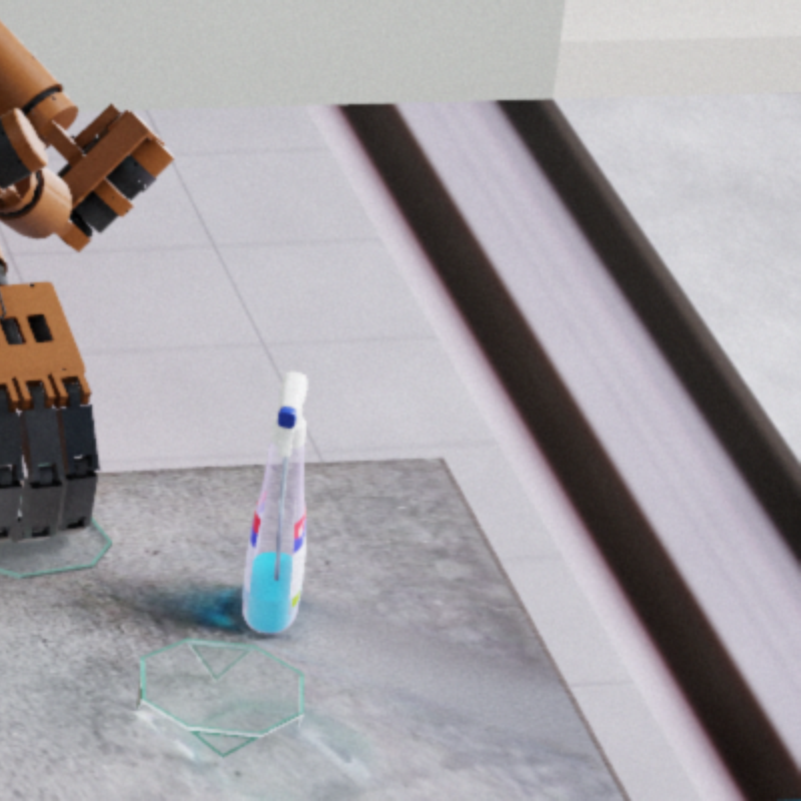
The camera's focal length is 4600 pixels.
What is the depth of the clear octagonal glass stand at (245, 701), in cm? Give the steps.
Real size ≈ 15.1 cm
Endpoints: (138, 690), (304, 707)
Size in pixels = √((304 − 138)² + (707 − 690)²) = 167 px
Depth = focal length × real size / size in pixels = 4600 × 15.1 / 167 = 415.9 cm
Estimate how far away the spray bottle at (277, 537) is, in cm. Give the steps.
Real size ≈ 5.3 cm
Endpoints: (250, 535), (305, 541)
Size in pixels = √((305 − 250)² + (541 − 535)²) = 55 px
Depth = focal length × real size / size in pixels = 4600 × 5.3 / 55 = 443.3 cm
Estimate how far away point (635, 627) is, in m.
5.927
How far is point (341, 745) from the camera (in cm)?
418.9
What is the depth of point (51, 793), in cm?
408.4
